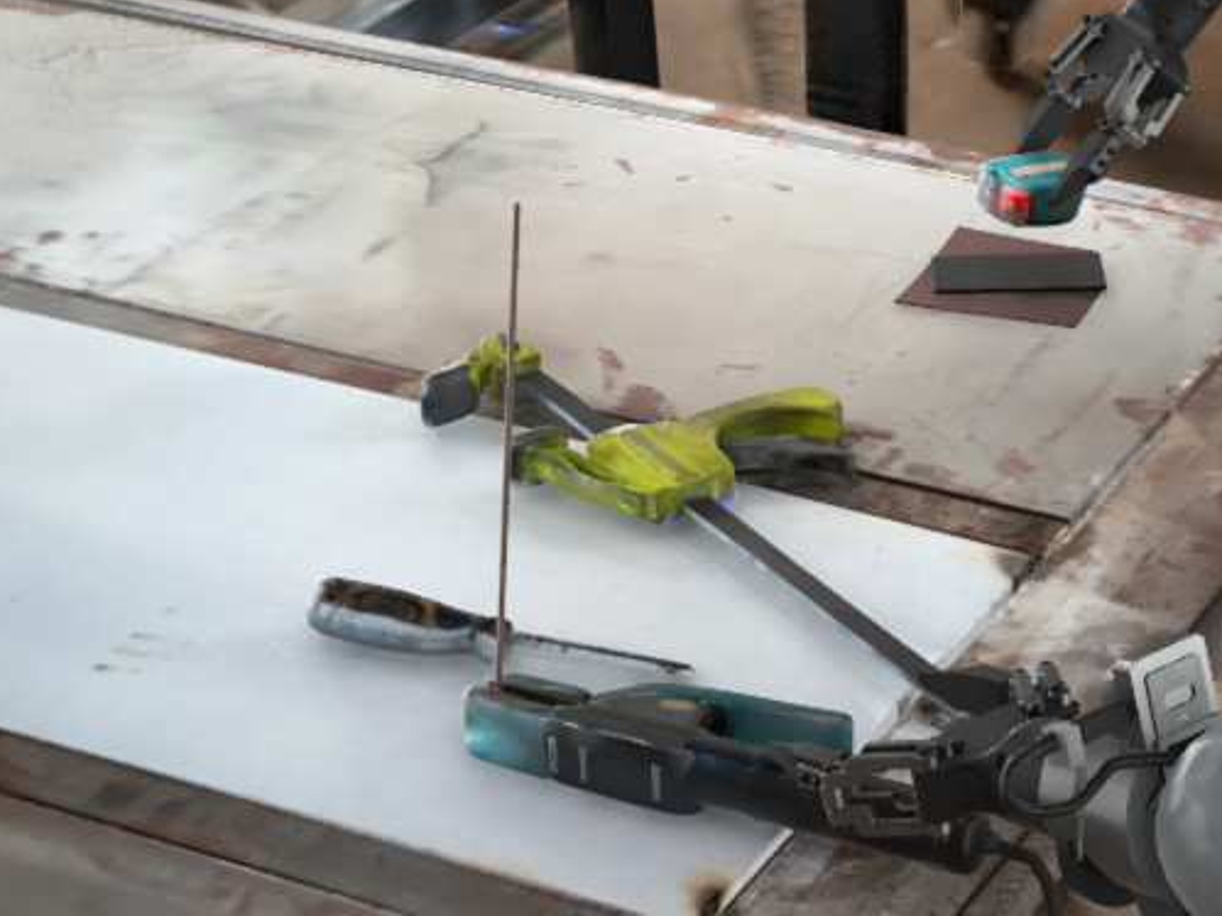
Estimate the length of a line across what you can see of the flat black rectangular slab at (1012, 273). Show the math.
Actual size ≈ 11.0 cm
Opposite edges: (933, 275), (1103, 271)
Size in pixels = sqrt((1103 - 933)^2 + (275 - 271)^2) = 170 px
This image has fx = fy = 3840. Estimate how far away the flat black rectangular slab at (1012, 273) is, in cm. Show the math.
Depth = focal length * actual size / size in pixels = 3840 * 11.0 / 170 = 248.5 cm
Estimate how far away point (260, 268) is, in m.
2.546
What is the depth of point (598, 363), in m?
2.399
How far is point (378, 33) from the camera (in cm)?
309.9
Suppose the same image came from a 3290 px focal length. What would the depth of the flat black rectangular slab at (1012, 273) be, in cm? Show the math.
Depth = focal length * actual size / size in pixels = 3290 * 11.0 / 170 = 212.9 cm
